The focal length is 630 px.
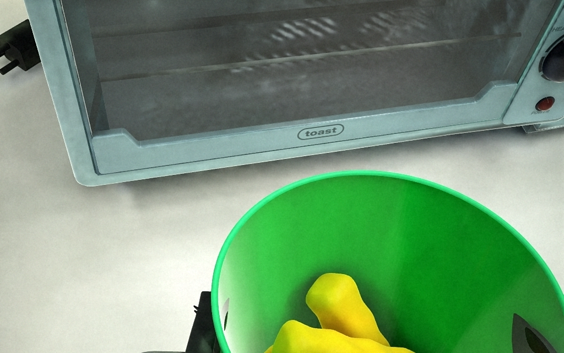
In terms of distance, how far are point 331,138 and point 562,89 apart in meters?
0.149

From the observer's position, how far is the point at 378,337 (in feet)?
0.586

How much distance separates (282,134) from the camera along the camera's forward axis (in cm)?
35.0

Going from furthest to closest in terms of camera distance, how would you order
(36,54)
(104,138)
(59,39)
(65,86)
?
1. (36,54)
2. (104,138)
3. (65,86)
4. (59,39)

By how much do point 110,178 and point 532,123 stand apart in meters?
0.269

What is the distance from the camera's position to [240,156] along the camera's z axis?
1.178 feet

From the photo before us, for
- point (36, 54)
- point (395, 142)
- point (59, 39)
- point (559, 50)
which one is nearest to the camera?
point (59, 39)

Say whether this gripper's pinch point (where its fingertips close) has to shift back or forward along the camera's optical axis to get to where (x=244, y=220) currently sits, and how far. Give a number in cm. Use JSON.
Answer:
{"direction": "back", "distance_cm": 2.0}

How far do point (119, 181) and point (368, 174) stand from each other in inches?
8.55

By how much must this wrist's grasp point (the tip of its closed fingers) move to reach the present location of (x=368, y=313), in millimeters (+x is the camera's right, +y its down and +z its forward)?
(3, -1, 9)

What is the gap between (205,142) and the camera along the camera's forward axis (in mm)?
338

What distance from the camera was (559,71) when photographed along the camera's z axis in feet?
1.175

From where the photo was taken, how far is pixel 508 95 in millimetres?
375

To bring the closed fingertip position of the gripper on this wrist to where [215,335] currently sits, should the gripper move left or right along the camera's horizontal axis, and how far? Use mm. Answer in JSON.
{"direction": "left", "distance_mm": 36}

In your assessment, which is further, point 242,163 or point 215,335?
point 242,163

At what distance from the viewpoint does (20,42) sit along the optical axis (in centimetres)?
42.9

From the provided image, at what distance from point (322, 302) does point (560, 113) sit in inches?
11.88

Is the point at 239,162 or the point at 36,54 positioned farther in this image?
the point at 36,54

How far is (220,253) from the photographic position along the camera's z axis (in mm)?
140

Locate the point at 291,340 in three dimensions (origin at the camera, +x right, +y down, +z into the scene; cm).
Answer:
(0.2, 4.0, 15.5)

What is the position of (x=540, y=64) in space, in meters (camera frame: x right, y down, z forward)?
(0.150, -0.065, 0.362)

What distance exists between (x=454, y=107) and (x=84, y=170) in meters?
0.214

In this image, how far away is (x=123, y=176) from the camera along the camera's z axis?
34.6 cm

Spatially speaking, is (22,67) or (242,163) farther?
(22,67)

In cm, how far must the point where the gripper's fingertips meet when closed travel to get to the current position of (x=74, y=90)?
18.8

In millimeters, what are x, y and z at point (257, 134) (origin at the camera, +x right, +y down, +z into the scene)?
(-13, -23, 344)

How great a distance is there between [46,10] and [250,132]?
12.6cm
